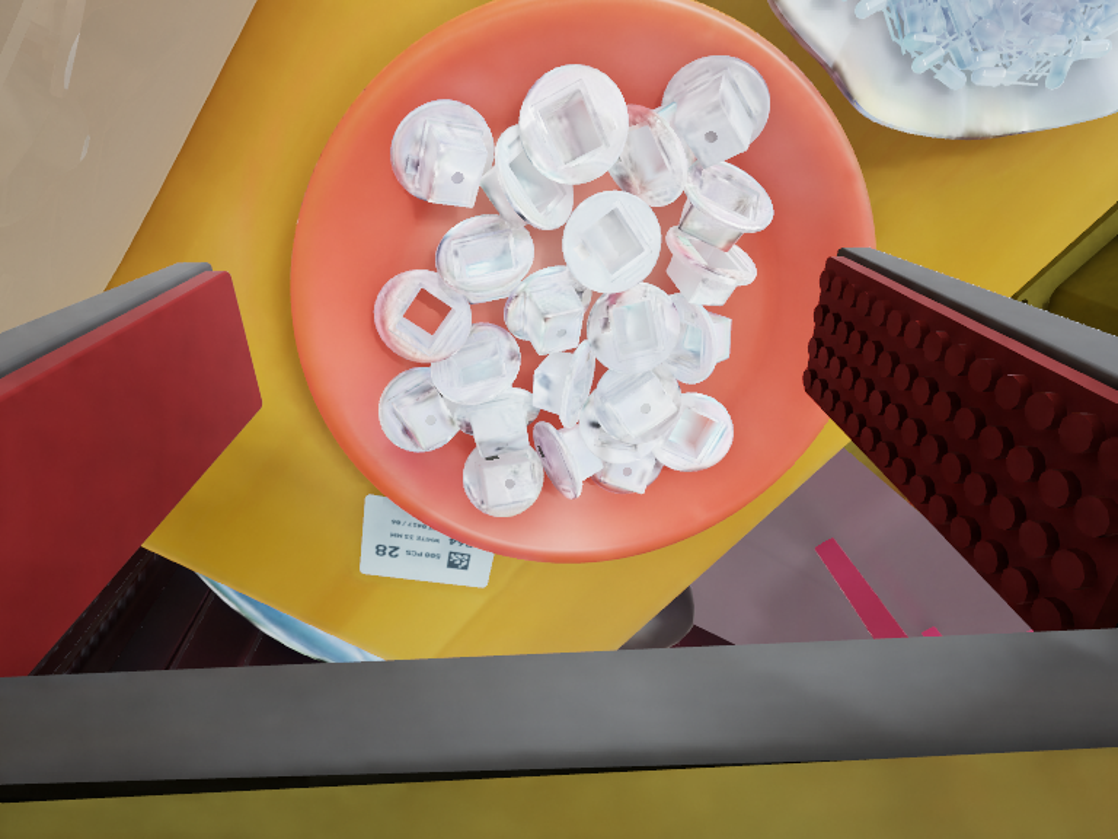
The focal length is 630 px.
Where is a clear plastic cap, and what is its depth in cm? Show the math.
Pixel: (714, 99)
Edges: (692, 61), (748, 145)
Size in pixels = √((748 − 692)² + (145 − 61)²) = 101 px
Physical size ≈ 3.0 cm
Depth = focal length × physical size ÷ size in pixels = 630 × 3.0 ÷ 101 = 18.7 cm
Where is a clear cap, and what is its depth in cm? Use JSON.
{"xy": [558, 388], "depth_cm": 22.7}
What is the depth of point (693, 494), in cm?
26.4
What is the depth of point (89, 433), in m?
0.06
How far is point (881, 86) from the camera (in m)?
0.20
